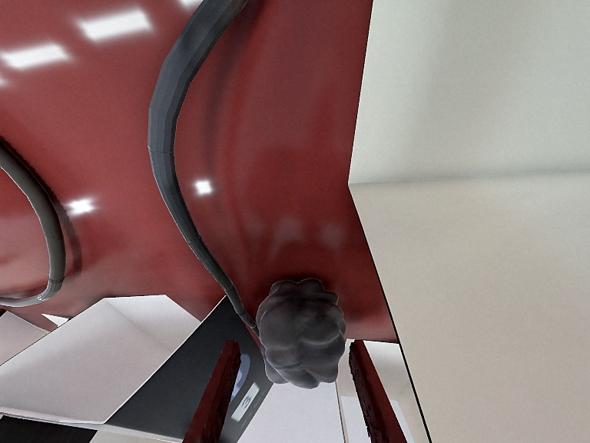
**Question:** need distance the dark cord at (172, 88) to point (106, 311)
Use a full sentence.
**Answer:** The estimated distance from point (106, 311) to the dark cord at (172, 88) is 19 centimetres.

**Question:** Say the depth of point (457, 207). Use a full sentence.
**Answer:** The depth of point (457, 207) is 5 centimetres.

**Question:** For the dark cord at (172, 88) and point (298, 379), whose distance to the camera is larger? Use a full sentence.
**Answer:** Between the dark cord at (172, 88) and point (298, 379), the greater distance from the camera belongs to point (298, 379).

